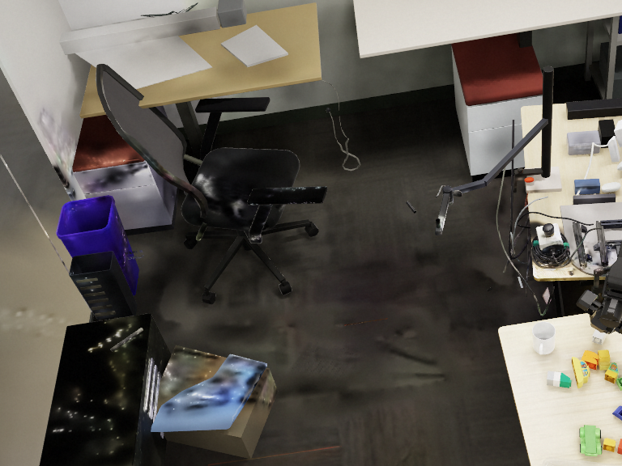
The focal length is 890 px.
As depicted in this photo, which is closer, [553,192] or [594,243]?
[594,243]

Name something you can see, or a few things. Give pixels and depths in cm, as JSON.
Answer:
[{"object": "long black block", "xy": [583, 112], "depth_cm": 348.8}, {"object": "green toy car", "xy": [590, 449], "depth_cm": 252.0}]

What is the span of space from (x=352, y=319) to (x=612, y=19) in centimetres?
187.0

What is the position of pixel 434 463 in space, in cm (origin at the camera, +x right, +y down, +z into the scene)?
(49.2, 92.2, 353.3)

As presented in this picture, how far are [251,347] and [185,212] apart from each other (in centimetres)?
69.2

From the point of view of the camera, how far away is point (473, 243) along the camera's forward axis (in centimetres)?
427.0

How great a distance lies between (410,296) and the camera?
412.2cm

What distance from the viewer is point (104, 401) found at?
3590 millimetres

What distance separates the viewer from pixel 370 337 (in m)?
4.004

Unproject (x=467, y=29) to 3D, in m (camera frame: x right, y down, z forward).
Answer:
(0.689, -0.895, 3.895)

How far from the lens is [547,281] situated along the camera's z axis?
403.9 cm

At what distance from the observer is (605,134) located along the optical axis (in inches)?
131.71

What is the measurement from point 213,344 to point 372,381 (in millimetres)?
786

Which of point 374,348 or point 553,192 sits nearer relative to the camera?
point 553,192

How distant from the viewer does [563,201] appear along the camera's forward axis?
3.233 metres

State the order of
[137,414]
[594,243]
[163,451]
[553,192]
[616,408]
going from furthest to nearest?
1. [163,451]
2. [137,414]
3. [553,192]
4. [594,243]
5. [616,408]

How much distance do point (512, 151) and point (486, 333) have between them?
115.4cm

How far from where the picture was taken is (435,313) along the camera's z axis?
403.1 cm
